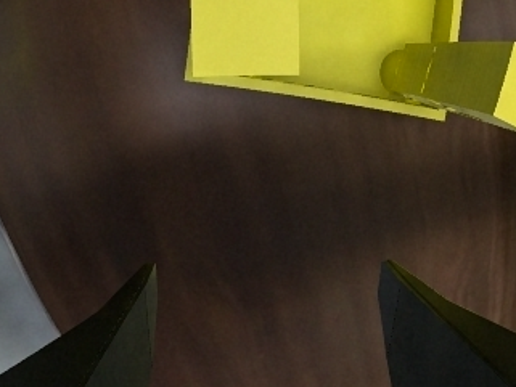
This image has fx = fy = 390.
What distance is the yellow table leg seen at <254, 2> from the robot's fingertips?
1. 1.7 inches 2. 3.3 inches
2

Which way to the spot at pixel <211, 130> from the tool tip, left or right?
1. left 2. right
1

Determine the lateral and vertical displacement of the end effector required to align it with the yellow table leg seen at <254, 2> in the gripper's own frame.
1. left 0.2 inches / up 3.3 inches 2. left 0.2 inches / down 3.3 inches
1

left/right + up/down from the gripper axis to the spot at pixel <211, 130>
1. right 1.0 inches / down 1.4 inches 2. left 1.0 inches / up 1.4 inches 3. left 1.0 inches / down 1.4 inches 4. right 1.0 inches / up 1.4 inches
2

